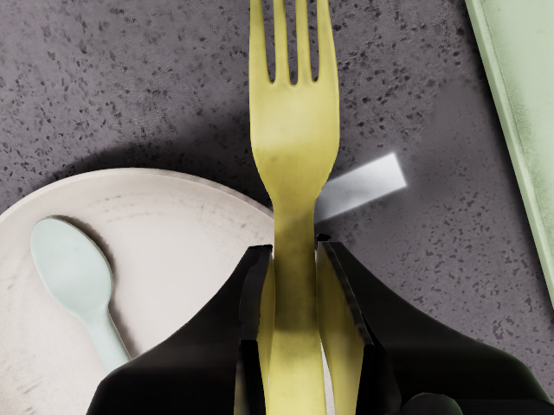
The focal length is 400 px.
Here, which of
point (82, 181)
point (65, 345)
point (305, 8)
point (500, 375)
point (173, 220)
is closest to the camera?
point (500, 375)

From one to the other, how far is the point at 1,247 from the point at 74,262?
0.032m

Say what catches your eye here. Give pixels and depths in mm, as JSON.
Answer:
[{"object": "yellow fork", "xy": [297, 387], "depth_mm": 129}, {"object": "spoon", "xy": [75, 280], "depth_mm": 201}]

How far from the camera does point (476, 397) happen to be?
0.050m

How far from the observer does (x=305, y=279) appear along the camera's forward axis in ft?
0.381

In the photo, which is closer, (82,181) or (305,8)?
(305,8)

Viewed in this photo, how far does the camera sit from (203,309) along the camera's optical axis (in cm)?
8.6

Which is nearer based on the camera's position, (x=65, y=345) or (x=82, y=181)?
(x=82, y=181)

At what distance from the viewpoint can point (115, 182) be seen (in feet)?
0.585

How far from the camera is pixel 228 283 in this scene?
0.098m

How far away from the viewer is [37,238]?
0.622 ft

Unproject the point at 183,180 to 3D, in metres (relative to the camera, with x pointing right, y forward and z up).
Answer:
(-0.040, 0.169, 0.012)

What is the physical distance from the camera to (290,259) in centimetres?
11.4

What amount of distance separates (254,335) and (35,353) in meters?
0.197

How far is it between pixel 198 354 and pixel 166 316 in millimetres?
155

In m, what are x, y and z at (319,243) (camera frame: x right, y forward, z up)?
(0.012, 0.112, -0.010)

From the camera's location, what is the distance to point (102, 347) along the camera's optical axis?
19.9 centimetres

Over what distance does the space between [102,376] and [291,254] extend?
6.57 inches
